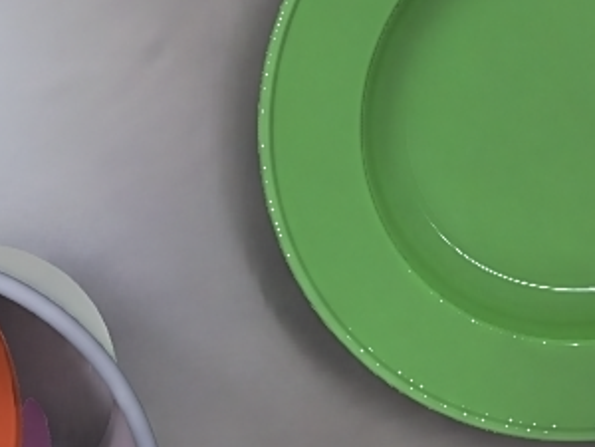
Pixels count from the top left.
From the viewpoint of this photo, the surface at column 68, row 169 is 273 mm away.
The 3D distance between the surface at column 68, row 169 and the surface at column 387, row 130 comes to 66 mm.
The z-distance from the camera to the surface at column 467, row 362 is 270 mm.
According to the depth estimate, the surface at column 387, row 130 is 274 mm from the camera.
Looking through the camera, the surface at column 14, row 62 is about 269 mm away.
